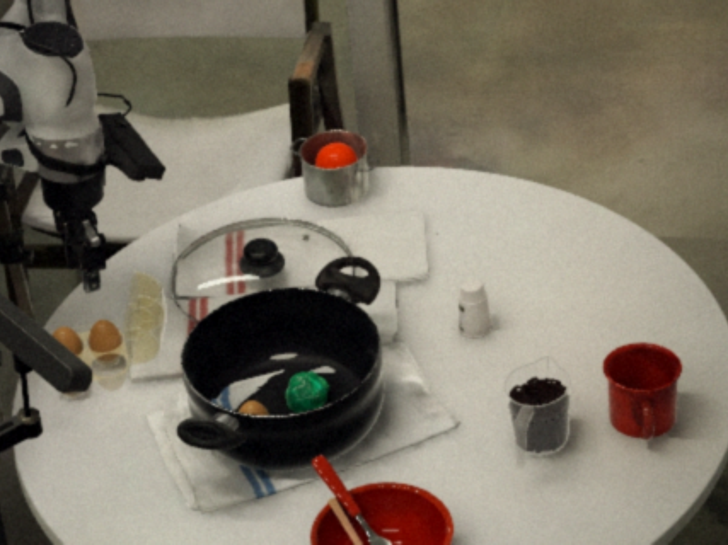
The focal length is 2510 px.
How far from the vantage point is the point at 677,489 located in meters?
2.926

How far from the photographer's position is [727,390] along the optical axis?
3058 mm

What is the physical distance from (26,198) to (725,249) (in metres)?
1.250

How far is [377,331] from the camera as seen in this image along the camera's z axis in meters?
3.029

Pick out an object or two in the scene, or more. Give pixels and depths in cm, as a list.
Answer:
- red mug [635, 397]: 296.0 cm
- black pot [244, 351]: 314.4 cm
- clear cup [554, 433]: 296.8 cm
- white towel [387, 251]: 331.9 cm
- white shaker bottle [471, 309]: 314.8 cm
- small silver pot [326, 186]: 339.5 cm

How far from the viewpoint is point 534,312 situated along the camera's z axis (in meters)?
3.206

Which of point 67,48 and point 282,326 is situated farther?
point 282,326

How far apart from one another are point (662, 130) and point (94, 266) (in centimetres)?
193.7

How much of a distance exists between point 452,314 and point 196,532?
0.488 m

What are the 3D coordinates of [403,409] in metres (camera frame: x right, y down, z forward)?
(0.048, 0.167, 3.067)

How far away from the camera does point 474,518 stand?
2.914 meters

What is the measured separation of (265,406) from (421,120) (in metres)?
1.803

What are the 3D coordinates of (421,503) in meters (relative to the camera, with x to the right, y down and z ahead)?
(0.066, 0.264, 2.873)

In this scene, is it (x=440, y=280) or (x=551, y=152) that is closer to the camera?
(x=440, y=280)

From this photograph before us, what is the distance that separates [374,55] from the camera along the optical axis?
4.288 m

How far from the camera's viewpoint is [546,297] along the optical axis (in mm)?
3229

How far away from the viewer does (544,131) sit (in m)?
4.761

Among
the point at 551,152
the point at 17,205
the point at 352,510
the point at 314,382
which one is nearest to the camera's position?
the point at 352,510
